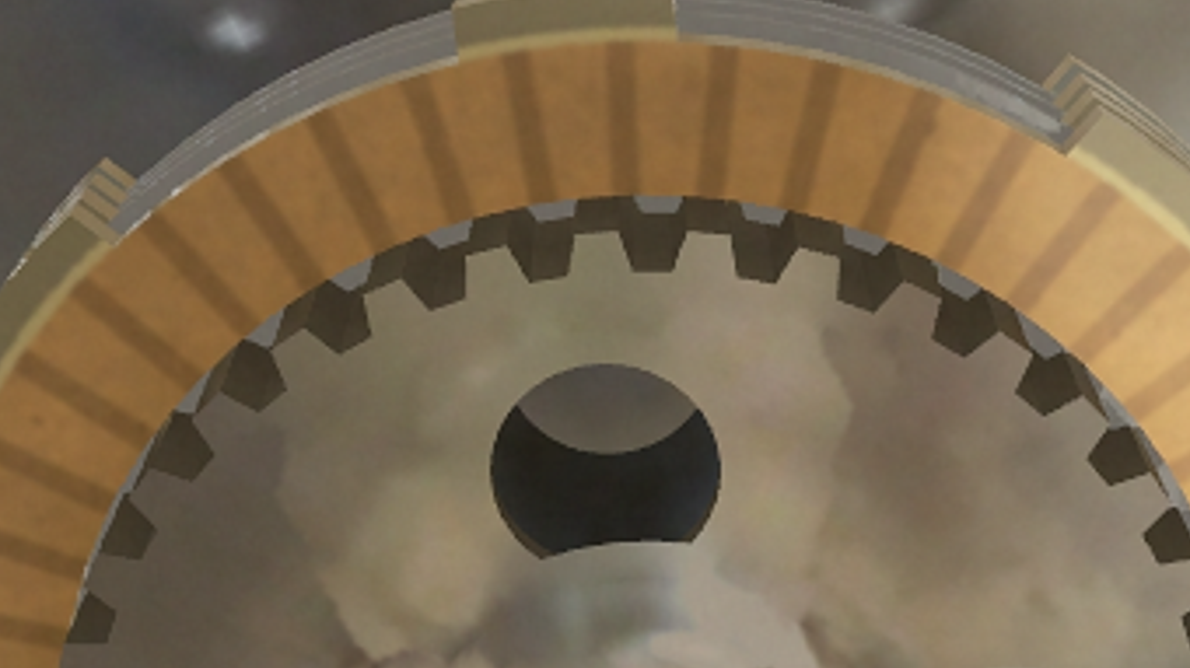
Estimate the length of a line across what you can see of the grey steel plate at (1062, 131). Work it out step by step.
True size ≈ 2.8 cm
Edge pixels: (694, 10), (1059, 119)
Size in pixels = √((1059 − 694)² + (119 − 10)²) = 381 px
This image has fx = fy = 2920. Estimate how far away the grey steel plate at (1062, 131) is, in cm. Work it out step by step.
Distance = focal length × true size ÷ size in pixels = 2920 × 2.8 ÷ 381 = 21.5 cm
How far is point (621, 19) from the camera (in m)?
0.206
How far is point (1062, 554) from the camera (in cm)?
21.3
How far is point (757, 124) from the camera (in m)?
0.209
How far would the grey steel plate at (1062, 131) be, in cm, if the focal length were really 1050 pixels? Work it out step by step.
Distance = focal length × true size ÷ size in pixels = 1050 × 2.8 ÷ 381 = 7.7 cm
